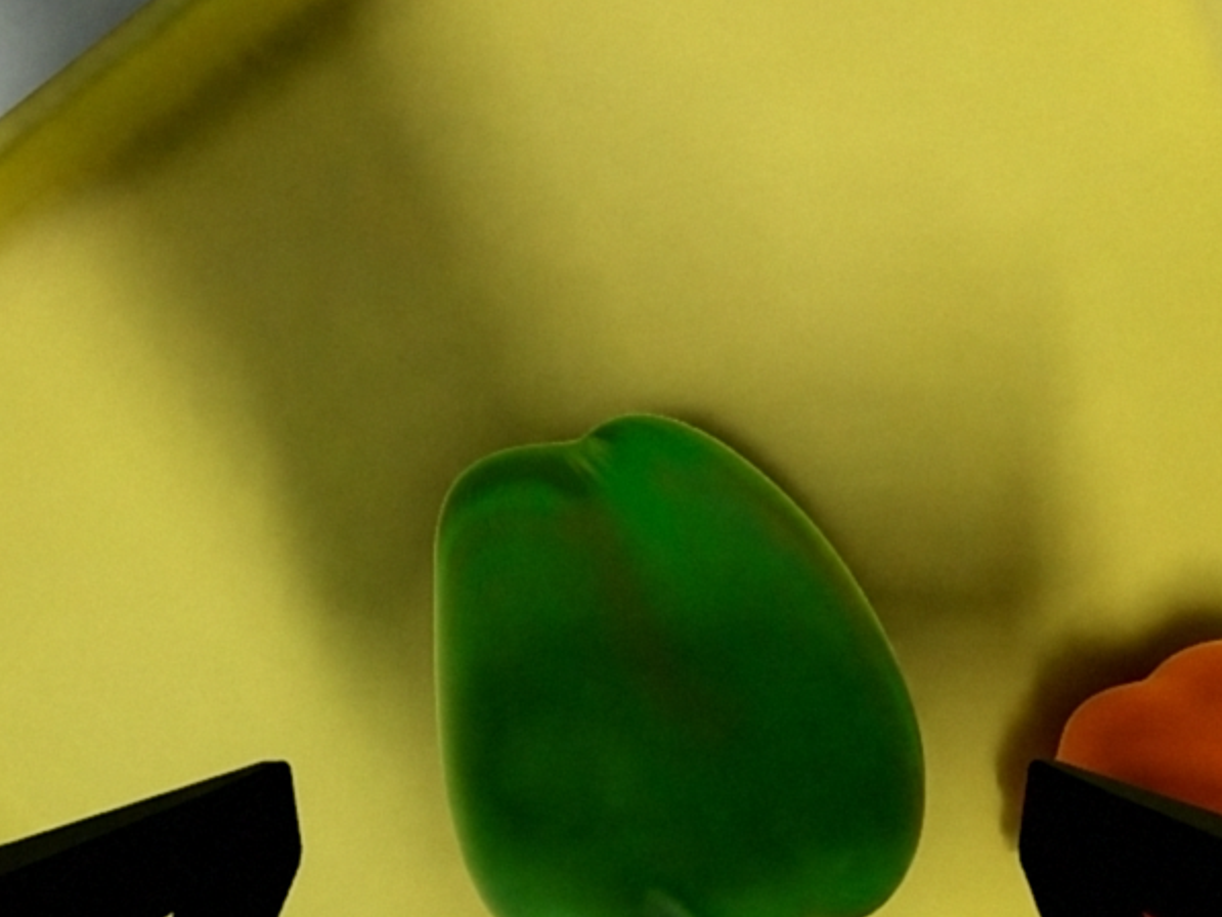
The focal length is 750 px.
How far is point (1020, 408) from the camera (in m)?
0.139
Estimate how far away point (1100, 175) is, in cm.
12.9
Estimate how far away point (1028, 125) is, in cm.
12.7
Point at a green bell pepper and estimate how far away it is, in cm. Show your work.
Location: (762, 803)
Endpoints: (444, 780), (892, 650)
Apparent size = sqrt((892 - 444)^2 + (780 - 650)^2) = 466 px
Real size: about 6.5 cm
Distance = focal length * real size / apparent size = 750 * 6.5 / 466 = 10.5 cm
